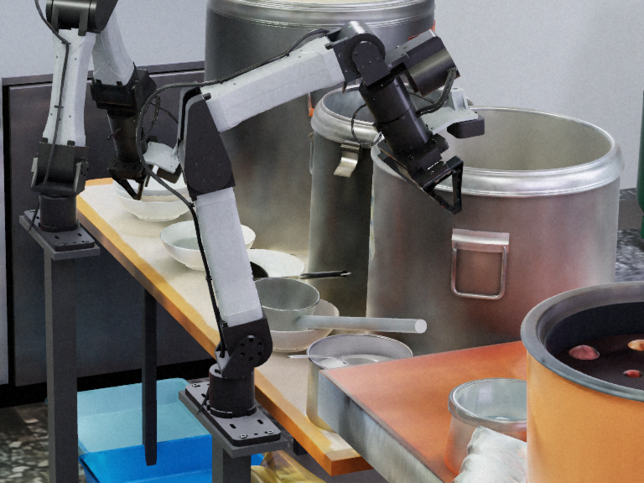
Q1. How much more depth does the point at (454, 382) have than the point at (532, 355)? (in cm)
A1. About 56 cm.

Q2. quick q: the black ladle at pixel (304, 275) under 780 cm from the cam? Yes or no?
A2. Yes.

Q3. How far are the white bowl at pixel (196, 261) and the black ladle at pixel (304, 275) from each other? (in cm)
A3. About 29 cm.

Q4. Report the depth value at the white bowl at pixel (196, 261). (in cm)
A4. About 379 cm.

